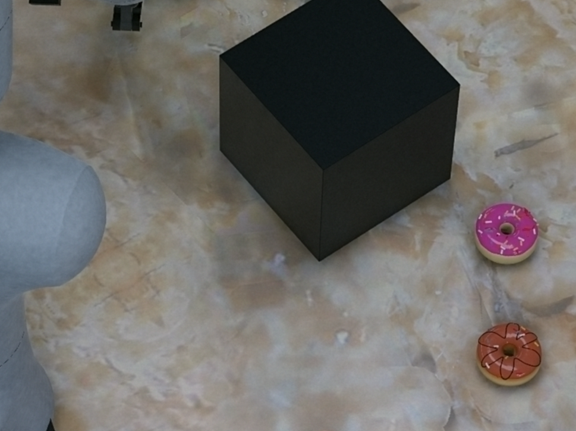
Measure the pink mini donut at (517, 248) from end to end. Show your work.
Physical size ≈ 5.5 cm
Edges: (474, 233), (538, 233)
Size in the image = 538 − 474 = 64 px
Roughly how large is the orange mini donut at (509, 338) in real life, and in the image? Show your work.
Physical size ≈ 5.5 cm
Edges: (475, 354), (541, 354)
Size in the image = 541 − 475 = 66 px
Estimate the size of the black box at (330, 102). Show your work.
Physical size ≈ 20.3 cm
Edges: (277, 19), (399, 210)
Size in the image = √((399 − 277)² + (210 − 19)²) = 227 px
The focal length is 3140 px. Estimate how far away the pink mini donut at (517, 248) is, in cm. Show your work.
Distance from the camera = focal length × physical size / size in the image = 3140 × 5.5 / 64 = 269.8 cm
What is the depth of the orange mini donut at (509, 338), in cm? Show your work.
Distance from the camera = focal length × physical size / size in the image = 3140 × 5.5 / 66 = 261.7 cm
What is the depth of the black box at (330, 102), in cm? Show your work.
Distance from the camera = focal length × physical size / size in the image = 3140 × 20.3 / 227 = 280.8 cm
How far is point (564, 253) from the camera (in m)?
2.707
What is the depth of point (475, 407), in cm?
262.5
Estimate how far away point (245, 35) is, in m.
2.838
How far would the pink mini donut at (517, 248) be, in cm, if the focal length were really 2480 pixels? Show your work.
Distance from the camera = focal length × physical size / size in the image = 2480 × 5.5 / 64 = 213.1 cm
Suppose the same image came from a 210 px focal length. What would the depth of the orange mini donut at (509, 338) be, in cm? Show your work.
Distance from the camera = focal length × physical size / size in the image = 210 × 5.5 / 66 = 17.5 cm
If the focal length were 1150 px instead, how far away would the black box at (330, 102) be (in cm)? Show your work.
Distance from the camera = focal length × physical size / size in the image = 1150 × 20.3 / 227 = 102.8 cm
